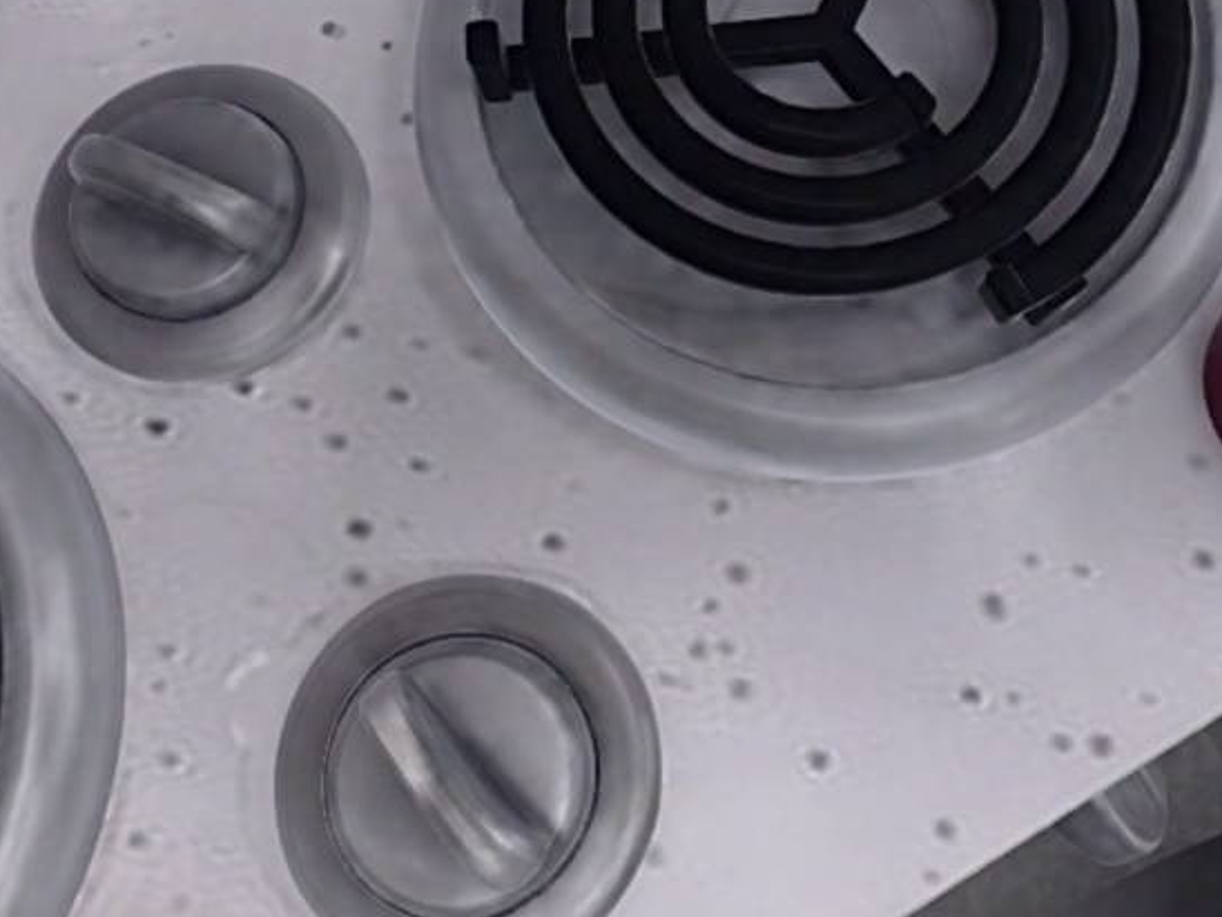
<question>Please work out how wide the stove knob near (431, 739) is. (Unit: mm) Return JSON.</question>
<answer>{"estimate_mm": 35}</answer>
